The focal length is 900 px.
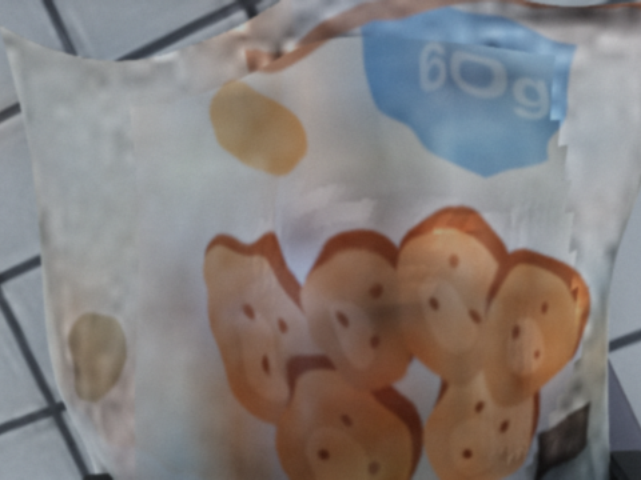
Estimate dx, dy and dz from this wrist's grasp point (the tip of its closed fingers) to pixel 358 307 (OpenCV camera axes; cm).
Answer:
(-0.3, -3.6, -2.9)

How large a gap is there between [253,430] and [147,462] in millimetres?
21

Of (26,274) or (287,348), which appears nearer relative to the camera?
(287,348)

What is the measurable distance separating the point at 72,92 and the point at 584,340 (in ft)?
0.285

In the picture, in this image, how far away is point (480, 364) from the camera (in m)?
0.117

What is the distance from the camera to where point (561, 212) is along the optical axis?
0.414 ft

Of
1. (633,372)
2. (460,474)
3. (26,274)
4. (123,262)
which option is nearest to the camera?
(460,474)

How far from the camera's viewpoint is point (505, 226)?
0.123 meters

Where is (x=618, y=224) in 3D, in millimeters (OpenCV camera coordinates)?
(43, -2, 128)

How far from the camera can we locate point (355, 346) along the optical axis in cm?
11.7

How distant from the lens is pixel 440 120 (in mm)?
123

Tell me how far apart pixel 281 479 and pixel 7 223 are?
0.499ft

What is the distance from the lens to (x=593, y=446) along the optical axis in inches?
5.03

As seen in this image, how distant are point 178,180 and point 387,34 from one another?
0.038 metres

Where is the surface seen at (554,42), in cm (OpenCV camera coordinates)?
(3.3, -2.8, 12.5)

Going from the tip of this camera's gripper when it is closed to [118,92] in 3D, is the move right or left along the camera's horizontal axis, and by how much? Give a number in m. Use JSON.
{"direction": "left", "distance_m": 0.039}

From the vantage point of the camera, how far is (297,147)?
126 millimetres

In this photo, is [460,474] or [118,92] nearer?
[460,474]

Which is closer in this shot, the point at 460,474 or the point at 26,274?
the point at 460,474

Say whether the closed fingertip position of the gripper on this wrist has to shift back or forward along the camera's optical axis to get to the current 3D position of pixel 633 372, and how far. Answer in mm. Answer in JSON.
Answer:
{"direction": "forward", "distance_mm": 76}

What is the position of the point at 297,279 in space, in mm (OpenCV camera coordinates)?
(-3, 5, 121)

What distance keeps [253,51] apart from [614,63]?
52 mm

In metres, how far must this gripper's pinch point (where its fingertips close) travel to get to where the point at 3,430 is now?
0.144

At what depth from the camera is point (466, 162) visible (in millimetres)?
123

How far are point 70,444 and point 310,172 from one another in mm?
158

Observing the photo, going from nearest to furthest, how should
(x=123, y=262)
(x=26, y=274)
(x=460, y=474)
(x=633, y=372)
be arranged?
(x=460, y=474), (x=123, y=262), (x=633, y=372), (x=26, y=274)

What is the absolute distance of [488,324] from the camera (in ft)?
0.390
